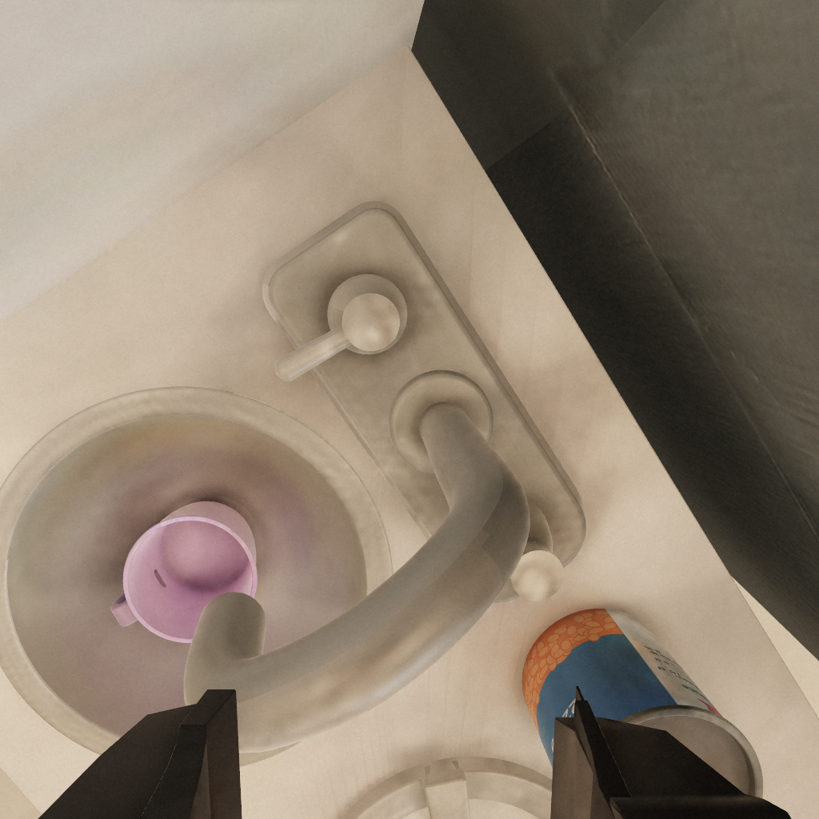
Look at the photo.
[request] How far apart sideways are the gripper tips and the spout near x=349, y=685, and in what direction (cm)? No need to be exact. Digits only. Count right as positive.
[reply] -1
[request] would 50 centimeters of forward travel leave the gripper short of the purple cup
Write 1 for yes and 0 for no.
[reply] 0
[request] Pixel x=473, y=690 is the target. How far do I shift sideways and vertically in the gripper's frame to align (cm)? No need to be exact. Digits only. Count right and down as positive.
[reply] [+3, +11]
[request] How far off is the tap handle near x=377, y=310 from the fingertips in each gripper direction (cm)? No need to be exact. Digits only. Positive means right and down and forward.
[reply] [-1, -5, +14]
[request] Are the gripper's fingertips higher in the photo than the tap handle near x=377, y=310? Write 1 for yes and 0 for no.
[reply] 0
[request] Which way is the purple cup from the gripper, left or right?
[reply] left
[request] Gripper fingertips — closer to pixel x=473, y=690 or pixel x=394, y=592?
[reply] pixel x=394, y=592
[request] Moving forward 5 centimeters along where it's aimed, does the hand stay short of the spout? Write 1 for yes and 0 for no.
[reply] 0
